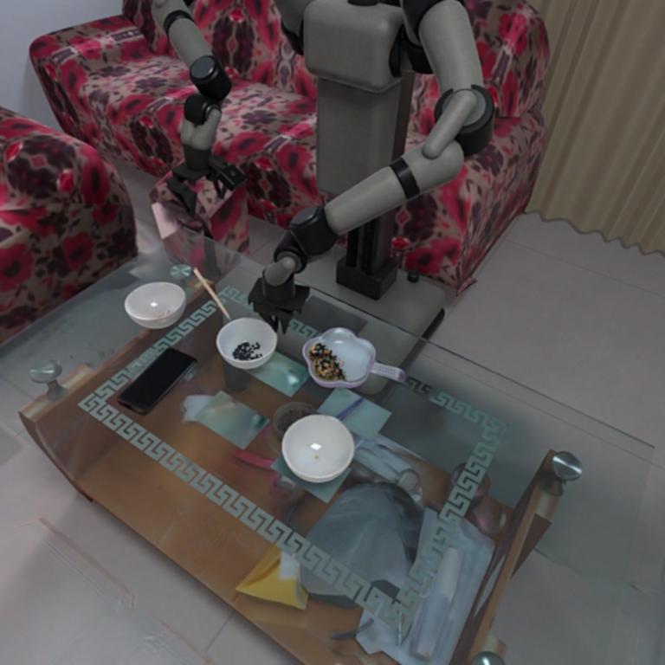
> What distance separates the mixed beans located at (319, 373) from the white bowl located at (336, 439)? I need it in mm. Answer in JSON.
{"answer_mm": 163}
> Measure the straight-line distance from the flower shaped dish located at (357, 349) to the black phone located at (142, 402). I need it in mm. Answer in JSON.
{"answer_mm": 435}
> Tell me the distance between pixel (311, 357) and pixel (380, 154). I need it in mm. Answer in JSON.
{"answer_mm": 477}
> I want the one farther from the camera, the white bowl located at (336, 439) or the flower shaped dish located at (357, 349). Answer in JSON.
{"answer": "flower shaped dish"}
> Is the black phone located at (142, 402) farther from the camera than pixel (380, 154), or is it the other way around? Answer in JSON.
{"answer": "pixel (380, 154)"}
